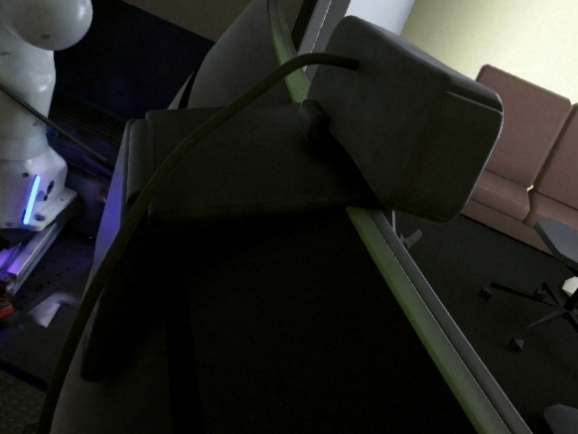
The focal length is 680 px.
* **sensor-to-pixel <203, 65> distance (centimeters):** 37.1
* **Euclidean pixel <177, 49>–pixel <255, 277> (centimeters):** 111.5
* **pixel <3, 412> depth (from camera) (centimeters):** 171.8
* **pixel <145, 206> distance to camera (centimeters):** 16.3
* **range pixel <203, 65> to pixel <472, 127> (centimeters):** 25.4
